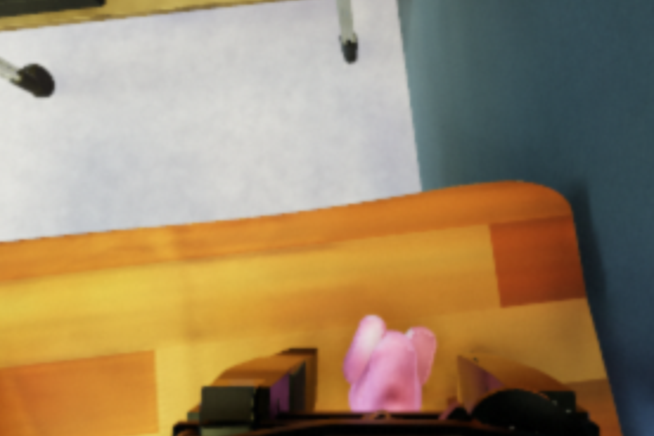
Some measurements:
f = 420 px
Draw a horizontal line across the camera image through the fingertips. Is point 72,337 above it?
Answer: yes
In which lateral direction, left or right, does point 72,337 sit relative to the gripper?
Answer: left
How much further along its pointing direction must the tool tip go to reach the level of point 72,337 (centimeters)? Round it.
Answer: 1 cm
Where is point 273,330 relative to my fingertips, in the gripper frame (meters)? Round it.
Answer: left by 0.04 m; up by 0.02 m; forward by 0.01 m
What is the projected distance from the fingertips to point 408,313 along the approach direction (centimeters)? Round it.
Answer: 1 cm
